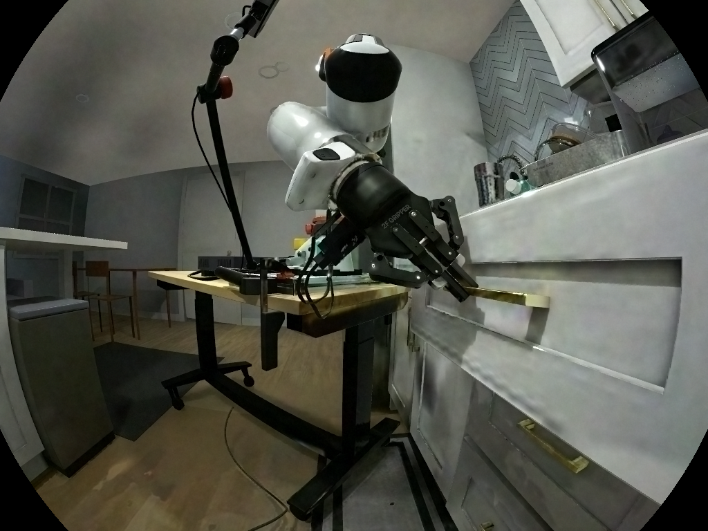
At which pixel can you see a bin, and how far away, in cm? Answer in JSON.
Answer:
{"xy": [69, 362], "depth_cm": 55.9}

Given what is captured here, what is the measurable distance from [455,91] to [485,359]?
175.4cm

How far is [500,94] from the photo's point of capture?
1.18 metres

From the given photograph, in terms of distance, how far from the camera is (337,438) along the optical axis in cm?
84.8

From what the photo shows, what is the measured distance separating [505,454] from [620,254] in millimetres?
459

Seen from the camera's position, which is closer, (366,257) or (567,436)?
(567,436)

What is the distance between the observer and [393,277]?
26.5 centimetres

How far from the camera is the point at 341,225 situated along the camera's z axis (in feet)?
1.20

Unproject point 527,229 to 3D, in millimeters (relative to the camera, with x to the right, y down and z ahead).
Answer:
(143, -30, 188)

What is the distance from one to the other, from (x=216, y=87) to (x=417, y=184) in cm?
115.7

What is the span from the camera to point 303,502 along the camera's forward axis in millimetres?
544

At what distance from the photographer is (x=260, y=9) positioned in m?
0.27

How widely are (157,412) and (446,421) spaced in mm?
1453

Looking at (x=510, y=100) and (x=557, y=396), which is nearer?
(x=557, y=396)

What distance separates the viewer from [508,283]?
225 millimetres

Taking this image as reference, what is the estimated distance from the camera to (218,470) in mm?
757

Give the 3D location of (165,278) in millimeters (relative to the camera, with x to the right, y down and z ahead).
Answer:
(-821, 56, 972)

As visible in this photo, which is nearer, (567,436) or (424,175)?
(567,436)
